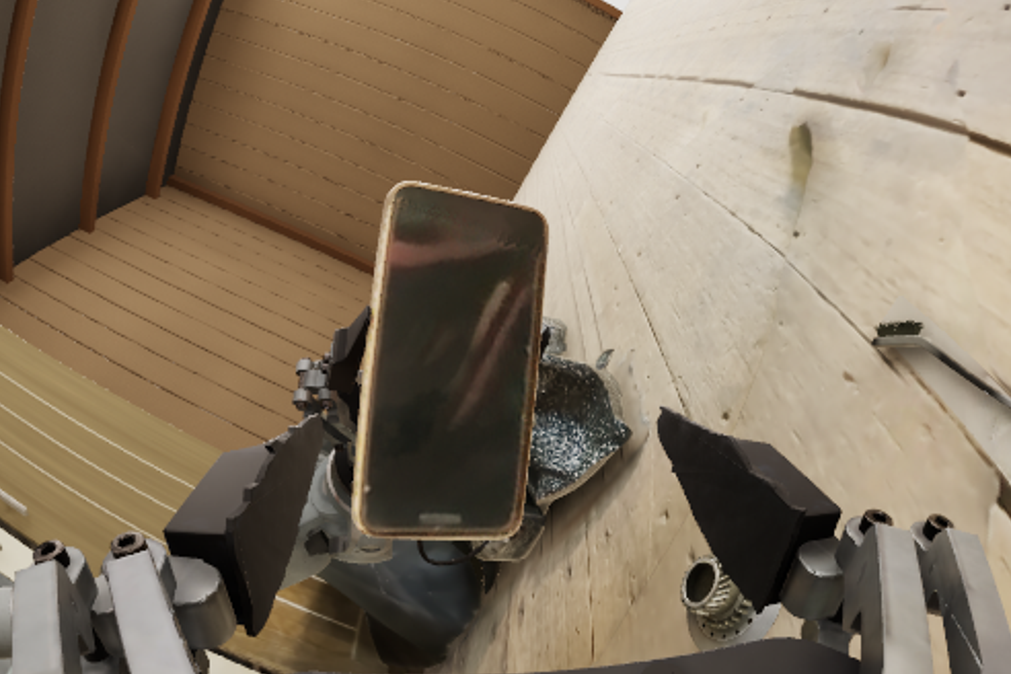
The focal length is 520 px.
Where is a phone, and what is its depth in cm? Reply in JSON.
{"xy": [455, 446], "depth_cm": 22.1}
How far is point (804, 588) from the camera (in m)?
0.066
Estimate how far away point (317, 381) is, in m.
0.252
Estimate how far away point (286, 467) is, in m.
0.094
